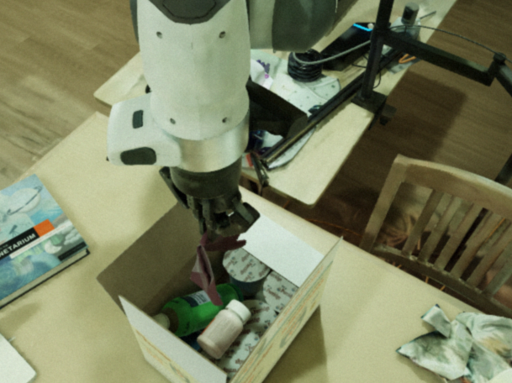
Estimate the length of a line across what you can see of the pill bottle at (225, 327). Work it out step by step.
Actual span ≈ 8.4 cm
Opposite edges: (205, 351), (237, 313)
Apparent span = √((237 − 205)² + (351 − 313)²) = 50 px
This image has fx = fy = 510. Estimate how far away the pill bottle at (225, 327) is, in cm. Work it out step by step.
Depth = focal length × actual span / apparent span = 510 × 8.4 / 50 = 85.7 cm
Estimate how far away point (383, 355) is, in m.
0.999
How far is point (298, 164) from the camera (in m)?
1.322
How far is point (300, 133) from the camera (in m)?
1.337
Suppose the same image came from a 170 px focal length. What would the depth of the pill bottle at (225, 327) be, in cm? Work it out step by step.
Depth = focal length × actual span / apparent span = 170 × 8.4 / 50 = 28.6 cm
